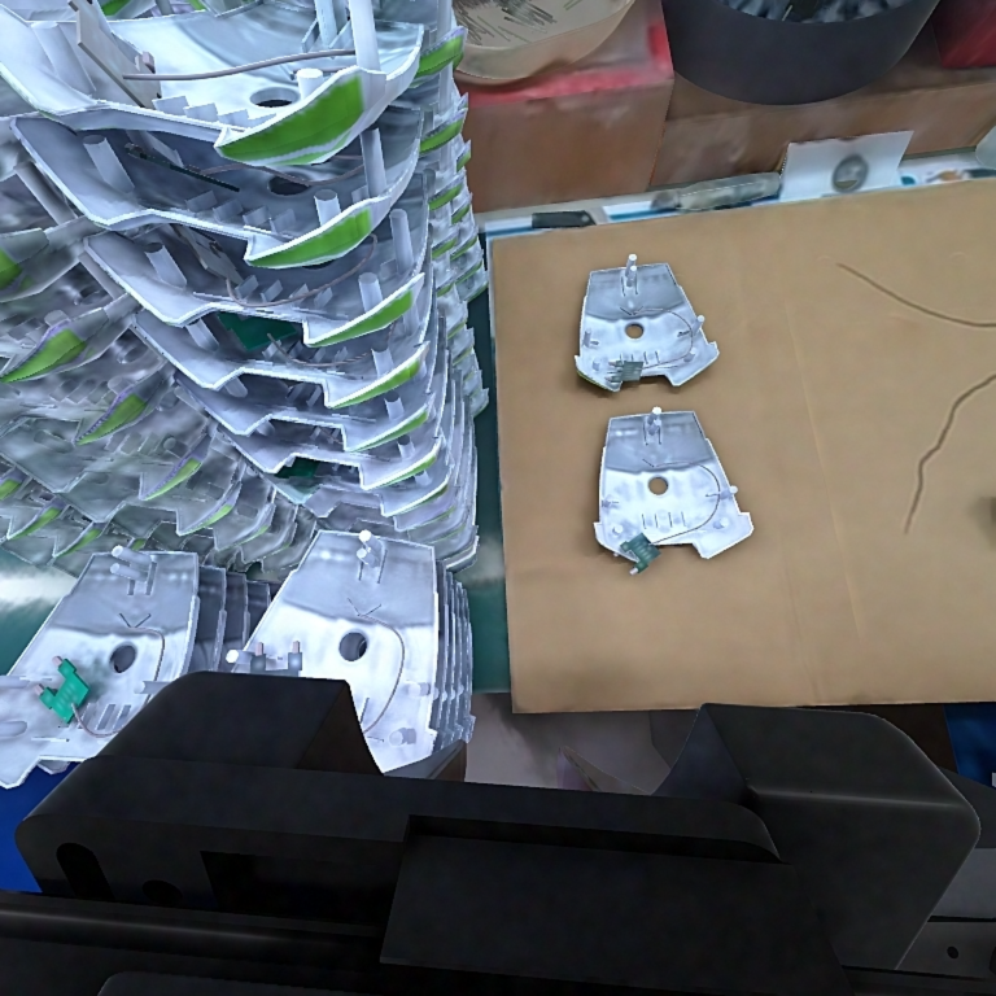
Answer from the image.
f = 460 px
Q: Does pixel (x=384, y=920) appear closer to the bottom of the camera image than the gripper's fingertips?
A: Yes.
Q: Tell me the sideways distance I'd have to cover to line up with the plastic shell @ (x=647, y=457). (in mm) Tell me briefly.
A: Just about 95 mm to the right.
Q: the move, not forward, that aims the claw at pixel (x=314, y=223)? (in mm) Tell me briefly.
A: Just 67 mm to the left and 158 mm up.
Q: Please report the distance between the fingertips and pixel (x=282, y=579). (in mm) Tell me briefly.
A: About 234 mm.
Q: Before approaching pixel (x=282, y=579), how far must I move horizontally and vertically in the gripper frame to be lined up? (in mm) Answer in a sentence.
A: The sideways and vertical offset from the gripper's axis to pixel (x=282, y=579) is 166 mm to the left and 40 mm down.
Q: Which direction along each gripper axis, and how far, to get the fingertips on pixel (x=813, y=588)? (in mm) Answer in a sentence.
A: In the end effector's own frame, reaching pixel (x=813, y=588) takes a move of 204 mm to the right, 45 mm down and 179 mm forward.
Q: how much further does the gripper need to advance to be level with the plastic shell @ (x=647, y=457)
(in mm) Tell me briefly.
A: About 234 mm.
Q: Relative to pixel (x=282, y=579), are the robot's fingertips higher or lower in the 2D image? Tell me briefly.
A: In the 2D image, the robot's fingertips appear lower than pixel (x=282, y=579).
